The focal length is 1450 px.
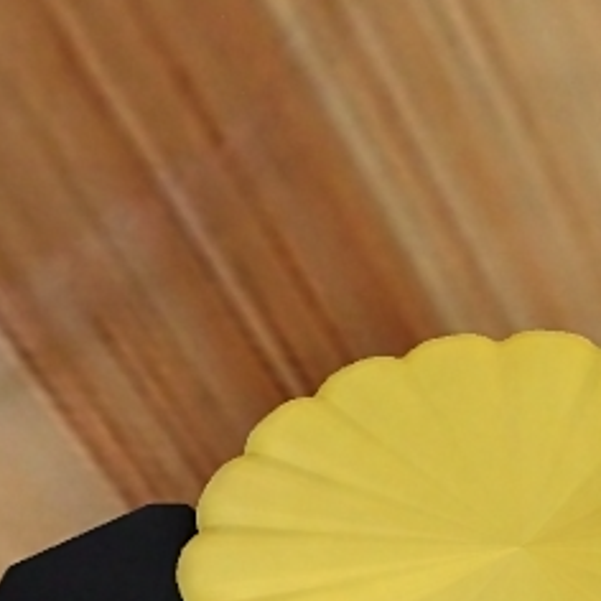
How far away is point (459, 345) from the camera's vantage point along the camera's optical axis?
0.08 meters

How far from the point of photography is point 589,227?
0.11 m

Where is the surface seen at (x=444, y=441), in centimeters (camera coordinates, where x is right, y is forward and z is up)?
(0.7, 7.3, -0.7)

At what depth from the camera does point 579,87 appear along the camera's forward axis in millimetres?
101

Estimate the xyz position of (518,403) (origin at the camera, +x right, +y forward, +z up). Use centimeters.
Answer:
(1.1, 7.5, -0.5)

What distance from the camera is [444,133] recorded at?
0.10 metres

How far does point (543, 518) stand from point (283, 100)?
0.04 meters

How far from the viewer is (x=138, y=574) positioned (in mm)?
69

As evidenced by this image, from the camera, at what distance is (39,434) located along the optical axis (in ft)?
0.38

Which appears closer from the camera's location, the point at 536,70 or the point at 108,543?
the point at 108,543

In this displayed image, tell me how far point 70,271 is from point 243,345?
0.047 ft

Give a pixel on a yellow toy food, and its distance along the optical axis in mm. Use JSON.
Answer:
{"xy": [581, 541], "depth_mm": 67}

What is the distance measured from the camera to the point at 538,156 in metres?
0.10

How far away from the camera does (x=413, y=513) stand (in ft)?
0.23
